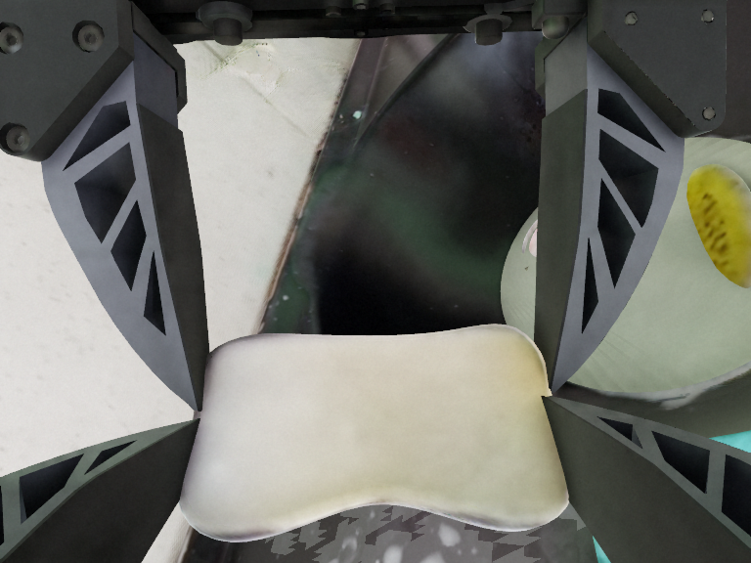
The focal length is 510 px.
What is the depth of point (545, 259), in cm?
12.8
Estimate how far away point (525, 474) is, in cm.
10.9
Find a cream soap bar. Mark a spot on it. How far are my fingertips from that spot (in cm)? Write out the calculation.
Where the fingertips would meet: pixel (369, 431), depth: about 12.0 cm
Cream soap bar: pixel (391, 426), depth: about 11.6 cm
Forward = object depth - fingertip depth = 11.6 - 12.0 = -0.4 cm
Right of the fingertips: about 0.5 cm
Down from the fingertips: about -0.2 cm
Straight-line distance = sqrt(forward^2 + right^2 + down^2) = sqrt((-0.4)^2 + 0.5^2 + (-0.2)^2) = 0.7 cm
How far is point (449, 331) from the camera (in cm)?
12.8
